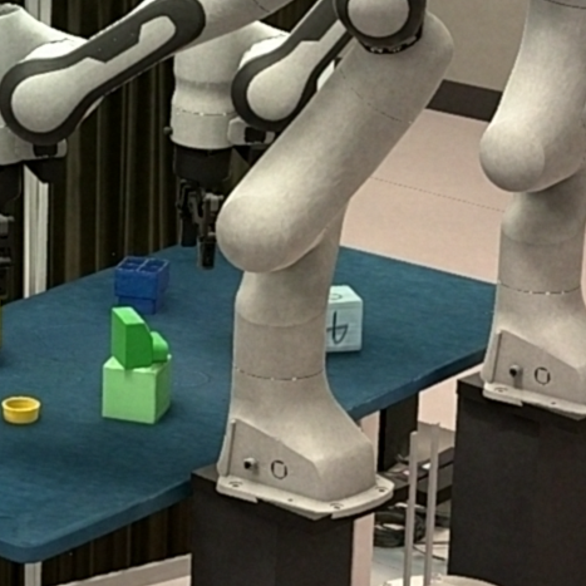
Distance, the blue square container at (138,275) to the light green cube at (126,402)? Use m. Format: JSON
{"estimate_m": 0.4}
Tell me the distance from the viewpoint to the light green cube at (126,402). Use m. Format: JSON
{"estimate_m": 4.0}
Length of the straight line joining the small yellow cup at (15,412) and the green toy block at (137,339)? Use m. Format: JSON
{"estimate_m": 0.2}
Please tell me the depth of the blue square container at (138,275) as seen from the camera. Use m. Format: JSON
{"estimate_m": 4.4}
